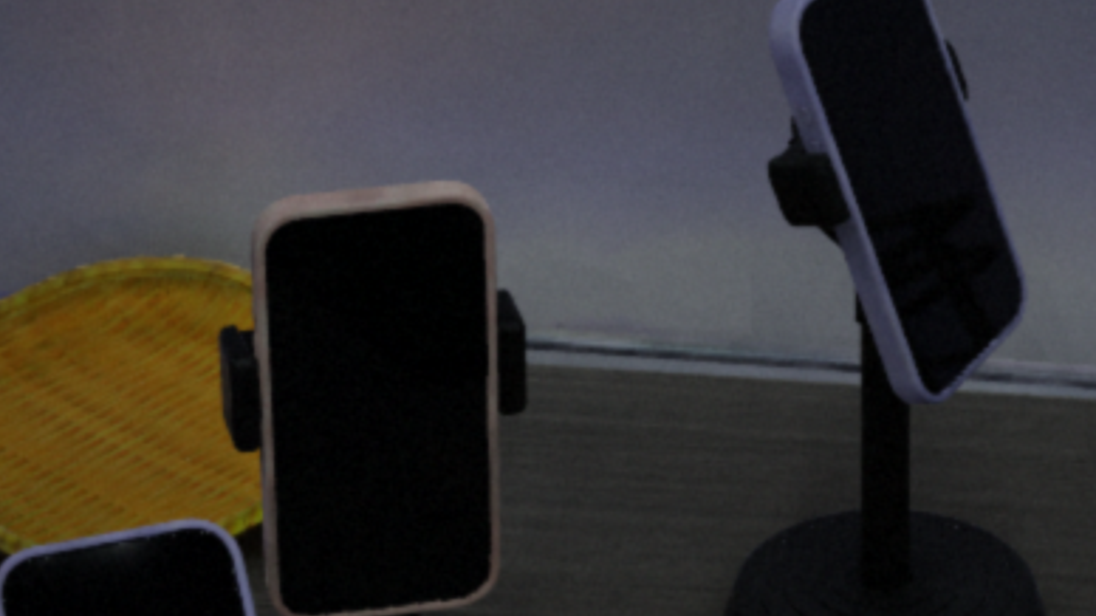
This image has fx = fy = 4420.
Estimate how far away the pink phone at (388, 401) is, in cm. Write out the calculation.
True size ≈ 7.5 cm
Edges: (260, 408), (497, 396)
Size in the image = √((497 − 260)² + (408 − 396)²) = 237 px
Distance = focal length × true size / size in the image = 4420 × 7.5 / 237 = 139.9 cm
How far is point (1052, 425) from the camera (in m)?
1.70
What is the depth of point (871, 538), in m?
1.55
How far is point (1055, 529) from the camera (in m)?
1.64
